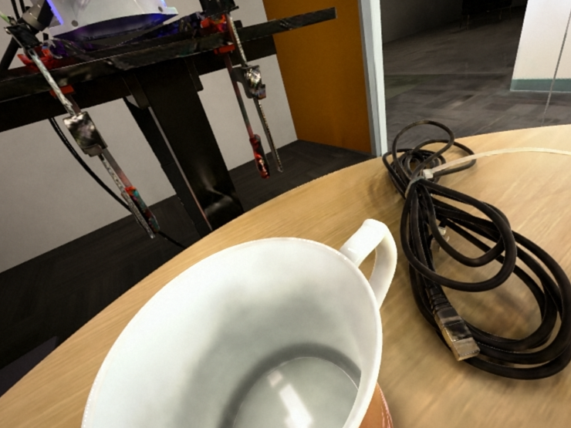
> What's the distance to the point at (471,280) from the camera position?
Looks like 17.9 cm.
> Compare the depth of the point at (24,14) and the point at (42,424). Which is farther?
Looks like the point at (24,14).
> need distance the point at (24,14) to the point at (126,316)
52.0 cm
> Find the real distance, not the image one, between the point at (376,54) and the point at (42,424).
My estimate is 193.8 cm.
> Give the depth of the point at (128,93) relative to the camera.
It's roughly 40.9 cm from the lens.
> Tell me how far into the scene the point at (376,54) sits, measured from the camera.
Roughly 160.3 cm.
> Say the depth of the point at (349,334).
11.7 cm.
